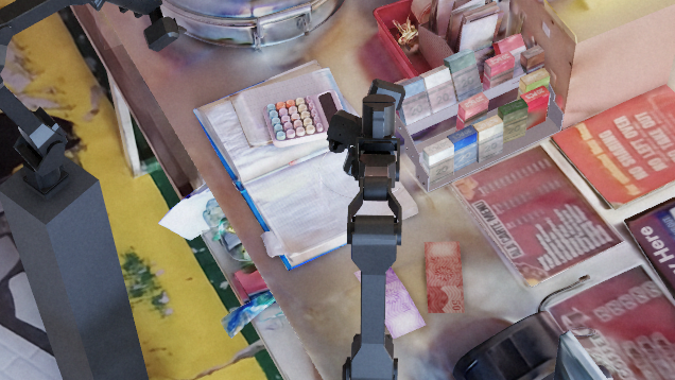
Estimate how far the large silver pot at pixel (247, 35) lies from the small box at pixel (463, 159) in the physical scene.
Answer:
0.54 m.
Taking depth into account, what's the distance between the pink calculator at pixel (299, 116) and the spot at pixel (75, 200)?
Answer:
0.46 m.
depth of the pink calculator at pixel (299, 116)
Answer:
2.65 m.
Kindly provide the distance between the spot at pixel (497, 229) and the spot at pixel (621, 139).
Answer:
0.33 m.
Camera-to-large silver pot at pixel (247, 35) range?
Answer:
2.81 m.
